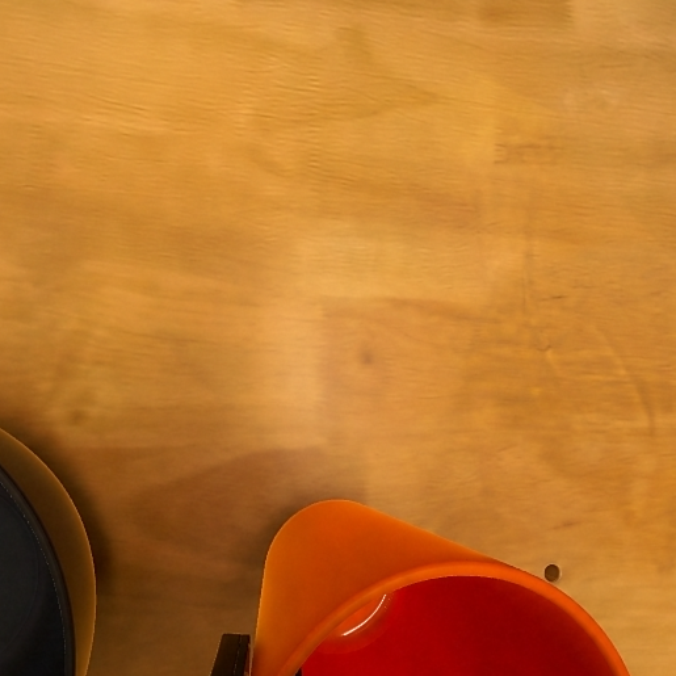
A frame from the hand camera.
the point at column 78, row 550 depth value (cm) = 9.1
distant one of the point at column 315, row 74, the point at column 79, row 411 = point at column 315, row 74
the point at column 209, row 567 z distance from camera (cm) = 14.2
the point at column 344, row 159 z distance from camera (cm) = 20.2
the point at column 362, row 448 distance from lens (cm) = 17.4
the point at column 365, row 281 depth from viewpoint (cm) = 19.2
